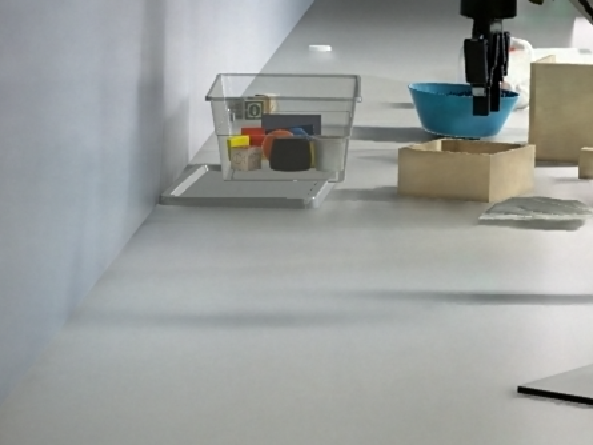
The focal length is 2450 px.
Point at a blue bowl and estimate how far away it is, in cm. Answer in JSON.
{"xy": [460, 116], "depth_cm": 374.7}
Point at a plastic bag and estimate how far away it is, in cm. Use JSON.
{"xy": [523, 208], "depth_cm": 301.8}
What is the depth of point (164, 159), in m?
3.126
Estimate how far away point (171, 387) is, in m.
2.011
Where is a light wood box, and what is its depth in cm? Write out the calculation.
Pixel: (463, 157)
Opposite edges: (398, 164), (534, 175)
Size in pixels = √((534 - 398)² + (175 - 164)²) = 136 px
True size ≈ 18.3 cm
Distance from the camera = focal length × true size / size in pixels = 2450 × 18.3 / 136 = 329.7 cm
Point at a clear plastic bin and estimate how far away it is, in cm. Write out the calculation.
Pixel: (273, 119)
Opposite edges: (214, 127), (352, 127)
Size in pixels = 352 - 214 = 138 px
True size ≈ 17.7 cm
Distance from the camera = focal length × true size / size in pixels = 2450 × 17.7 / 138 = 314.2 cm
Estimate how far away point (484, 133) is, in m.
3.775
